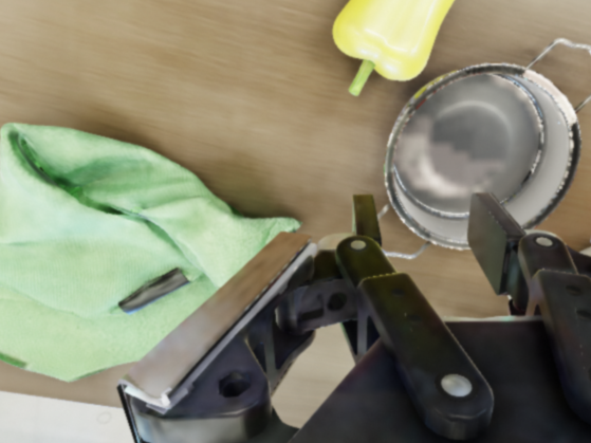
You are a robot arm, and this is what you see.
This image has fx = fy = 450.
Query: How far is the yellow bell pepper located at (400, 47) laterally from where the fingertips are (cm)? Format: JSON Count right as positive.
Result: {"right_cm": -0.5}
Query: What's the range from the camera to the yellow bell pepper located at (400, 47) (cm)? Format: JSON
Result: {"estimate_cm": 18.9}
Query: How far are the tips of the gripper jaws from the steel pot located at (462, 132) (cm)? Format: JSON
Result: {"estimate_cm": 9.8}
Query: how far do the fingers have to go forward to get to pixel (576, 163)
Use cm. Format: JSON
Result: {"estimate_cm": 6.0}
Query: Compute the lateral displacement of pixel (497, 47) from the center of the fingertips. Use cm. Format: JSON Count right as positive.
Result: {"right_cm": 5.3}
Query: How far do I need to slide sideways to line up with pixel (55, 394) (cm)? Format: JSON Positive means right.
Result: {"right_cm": -24.0}
